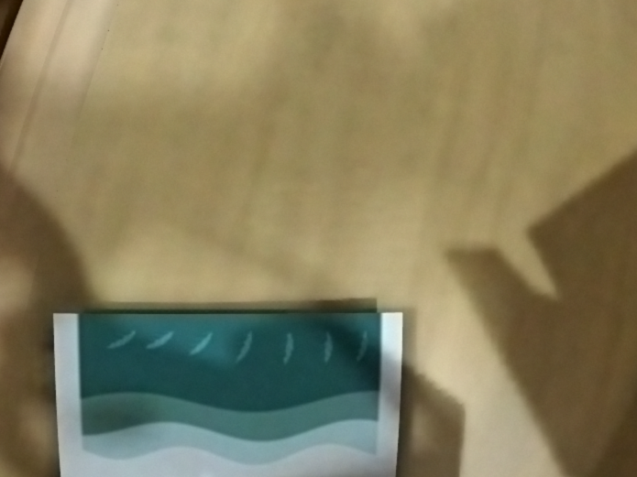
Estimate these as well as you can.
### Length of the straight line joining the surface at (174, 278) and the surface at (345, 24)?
About 0.063 m

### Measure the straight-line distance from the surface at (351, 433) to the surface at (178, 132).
About 0.067 m

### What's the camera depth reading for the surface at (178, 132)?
About 0.109 m

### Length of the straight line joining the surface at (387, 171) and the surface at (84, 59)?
About 0.066 m

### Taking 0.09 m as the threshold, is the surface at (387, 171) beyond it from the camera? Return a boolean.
True

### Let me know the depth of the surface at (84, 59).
About 0.106 m

